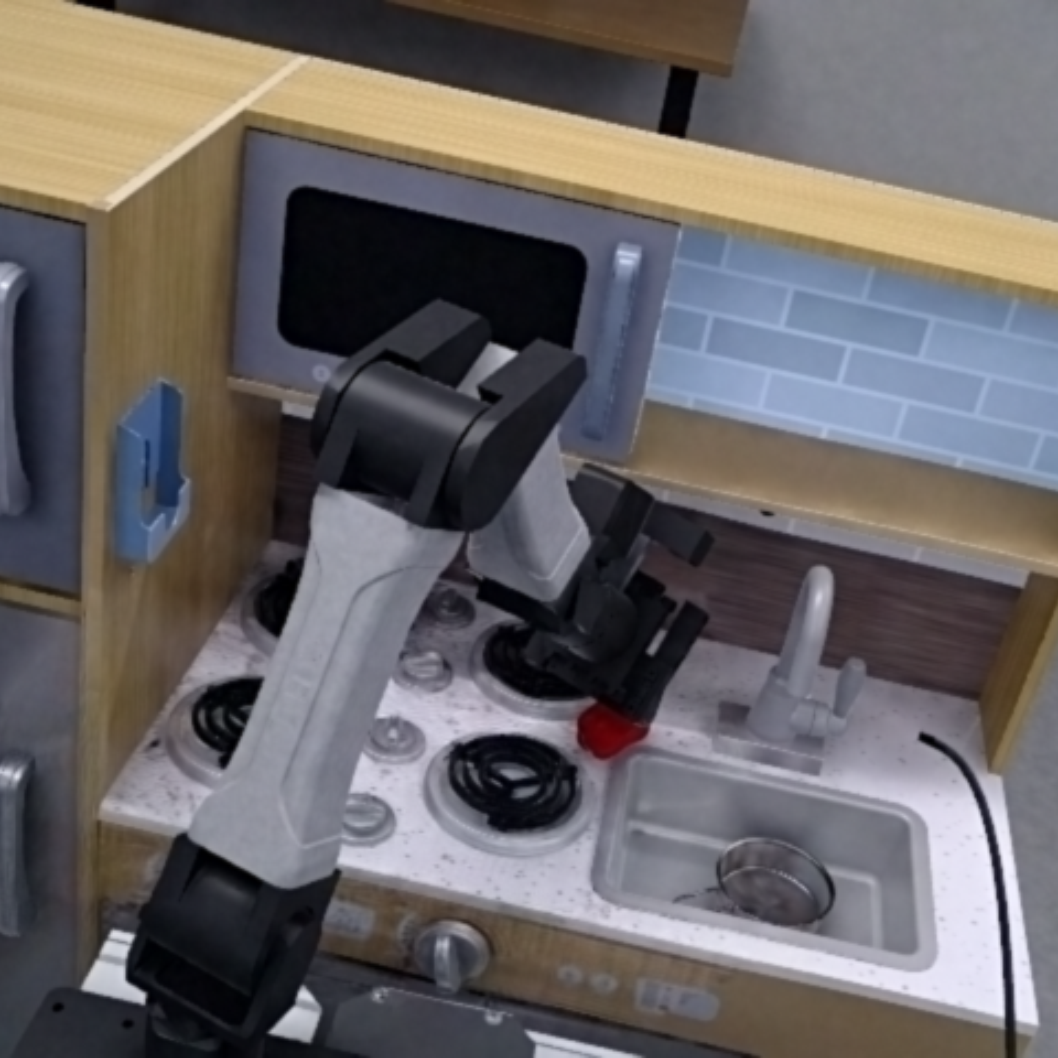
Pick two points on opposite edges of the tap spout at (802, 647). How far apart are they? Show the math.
Real size ≈ 10.1 cm
Endpoints: (789, 694), (826, 566)
Apparent size = sqrt((826 - 789)^2 + (694 - 566)^2) = 133 px
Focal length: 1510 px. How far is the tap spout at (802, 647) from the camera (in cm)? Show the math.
Distance from the camera = focal length * real size / apparent size = 1510 * 10.1 / 133 = 114.7 cm
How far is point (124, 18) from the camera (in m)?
1.18
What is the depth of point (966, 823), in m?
1.24
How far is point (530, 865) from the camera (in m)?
1.11
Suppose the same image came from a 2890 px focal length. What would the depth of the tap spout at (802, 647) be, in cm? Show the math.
Distance from the camera = focal length * real size / apparent size = 2890 * 10.1 / 133 = 219.5 cm
